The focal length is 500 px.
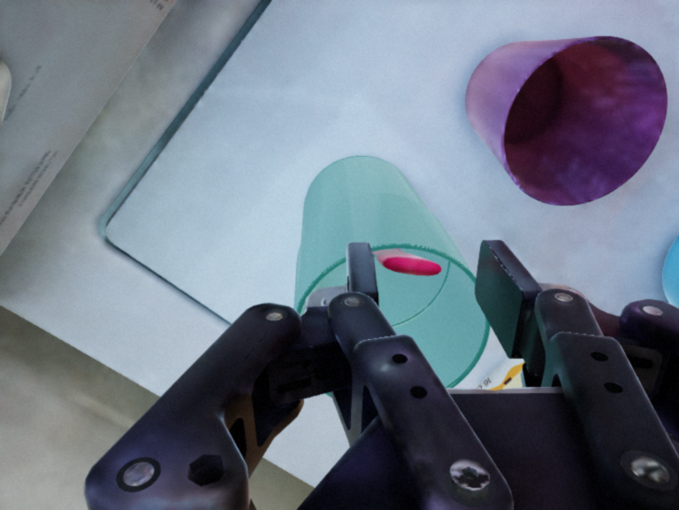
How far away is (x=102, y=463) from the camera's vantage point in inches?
2.97

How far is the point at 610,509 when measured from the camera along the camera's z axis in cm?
6.9

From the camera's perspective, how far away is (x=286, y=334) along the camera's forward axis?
10.9 centimetres

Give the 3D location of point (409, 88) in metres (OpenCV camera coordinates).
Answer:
(0.041, -0.097, 0.290)

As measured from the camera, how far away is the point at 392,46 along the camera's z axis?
0.280 metres

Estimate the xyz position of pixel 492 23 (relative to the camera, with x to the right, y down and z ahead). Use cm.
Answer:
(8.5, -12.9, 27.8)

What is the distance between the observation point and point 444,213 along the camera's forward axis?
32.4cm

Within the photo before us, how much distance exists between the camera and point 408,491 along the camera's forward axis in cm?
7.4

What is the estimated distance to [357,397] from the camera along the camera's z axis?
0.102m

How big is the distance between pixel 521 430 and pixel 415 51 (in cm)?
24.5

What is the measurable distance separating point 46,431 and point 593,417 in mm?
399

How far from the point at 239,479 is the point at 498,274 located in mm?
99

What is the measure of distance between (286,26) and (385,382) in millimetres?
241

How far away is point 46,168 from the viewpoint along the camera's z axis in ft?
0.900

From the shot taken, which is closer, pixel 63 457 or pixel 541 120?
pixel 541 120

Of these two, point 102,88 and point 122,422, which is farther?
point 122,422

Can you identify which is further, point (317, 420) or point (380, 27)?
point (317, 420)

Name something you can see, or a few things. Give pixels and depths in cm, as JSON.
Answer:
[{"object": "purple cup", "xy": [543, 136], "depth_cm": 29.8}, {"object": "red utensil", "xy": [428, 267], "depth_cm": 16.1}]
